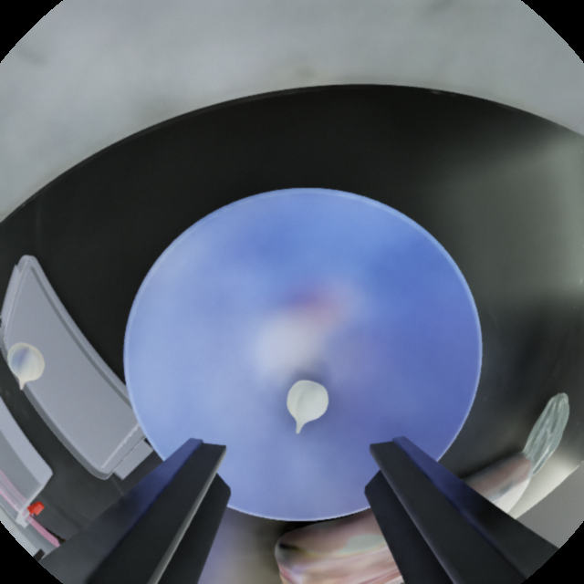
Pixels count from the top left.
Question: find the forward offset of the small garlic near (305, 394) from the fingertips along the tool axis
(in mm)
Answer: ~67 millimetres.

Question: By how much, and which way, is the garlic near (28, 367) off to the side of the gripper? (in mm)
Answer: Left: 224 millimetres.

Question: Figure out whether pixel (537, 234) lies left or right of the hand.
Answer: Right.

